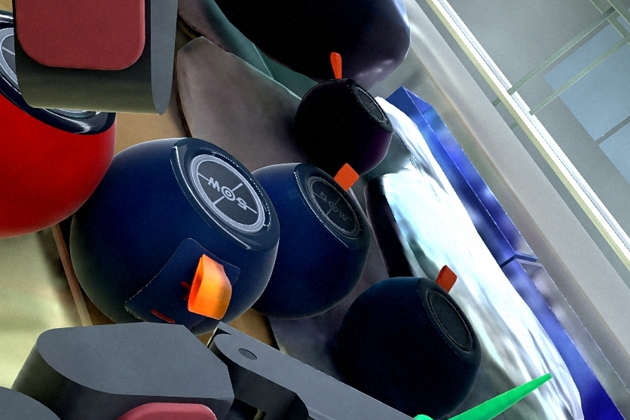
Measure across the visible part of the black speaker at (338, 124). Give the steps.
Physical span ≈ 12.9 cm
Endpoints: (310, 89), (373, 168)
Span in the image = √((373 − 310)² + (168 − 89)²) = 101 px
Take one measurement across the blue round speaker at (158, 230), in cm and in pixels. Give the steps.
Physical span ≈ 12.3 cm
Endpoints: (72, 217), (277, 249)
Span in the image = √((277 − 72)² + (249 − 217)²) = 207 px
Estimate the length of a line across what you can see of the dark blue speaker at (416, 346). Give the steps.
Physical span ≈ 13.0 cm
Endpoints: (342, 372), (473, 328)
Span in the image = √((473 − 342)² + (372 − 328)²) = 138 px
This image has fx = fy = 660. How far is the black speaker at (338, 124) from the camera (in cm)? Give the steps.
Distance = focal length × physical span / span in the image = 660 × 12.9 / 101 = 84.3 cm
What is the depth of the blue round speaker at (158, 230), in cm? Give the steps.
Distance = focal length × physical span / span in the image = 660 × 12.3 / 207 = 39.2 cm
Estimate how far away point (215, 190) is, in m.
0.41
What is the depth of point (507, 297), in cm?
90.1
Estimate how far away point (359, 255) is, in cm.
52.8
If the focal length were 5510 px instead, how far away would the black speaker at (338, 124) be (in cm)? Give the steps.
Distance = focal length × physical span / span in the image = 5510 × 12.9 / 101 = 703.8 cm
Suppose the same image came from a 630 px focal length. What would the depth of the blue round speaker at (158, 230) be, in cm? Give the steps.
Distance = focal length × physical span / span in the image = 630 × 12.3 / 207 = 37.4 cm
